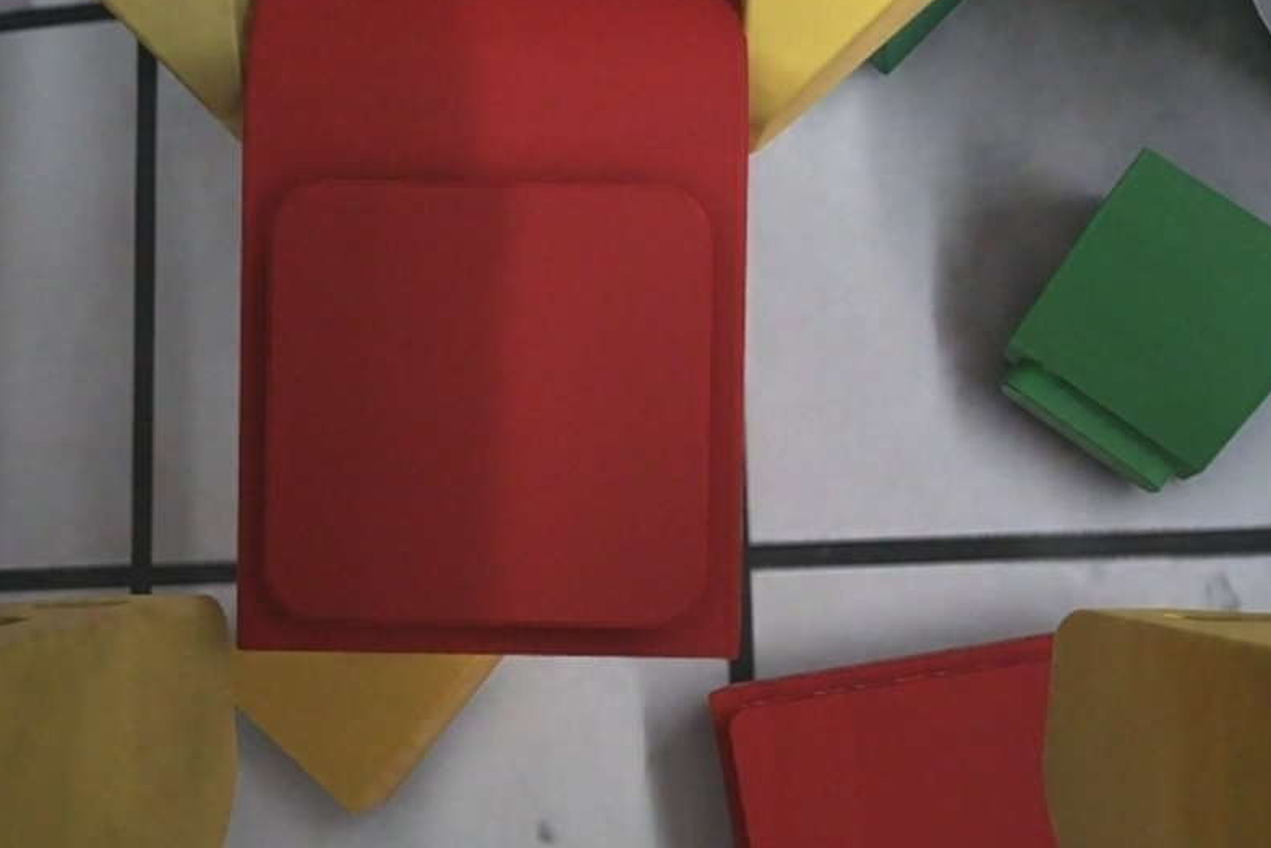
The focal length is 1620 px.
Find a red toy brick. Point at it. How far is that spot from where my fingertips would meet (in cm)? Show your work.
Where the fingertips would meet: at (645, 690), depth: about 10.7 cm
Red toy brick: at (448, 209), depth: about 9.7 cm
Ahead = object depth - fingertip depth = 9.7 - 10.7 = -1.0 cm
Right of the fingertips: about -1.2 cm
Down from the fingertips: about -3.1 cm
Total distance = sqrt(ahead^2 + right^2 + down^2) = sqrt((-1.0)^2 + (-1.2)^2 + (-3.1)^2) = 3.5 cm
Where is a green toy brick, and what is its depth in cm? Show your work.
Pixel: (1138, 328)
Edge pixels: (1086, 450), (1251, 212)
Apparent size = sqrt((1251 - 1086)^2 + (450 - 212)^2) = 290 px
Physical size: about 4.0 cm
Depth = focal length * physical size / apparent size = 1620 * 4.0 / 290 = 22.3 cm
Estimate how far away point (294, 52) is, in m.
0.10
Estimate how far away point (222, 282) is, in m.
0.28
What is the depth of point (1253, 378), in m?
0.21
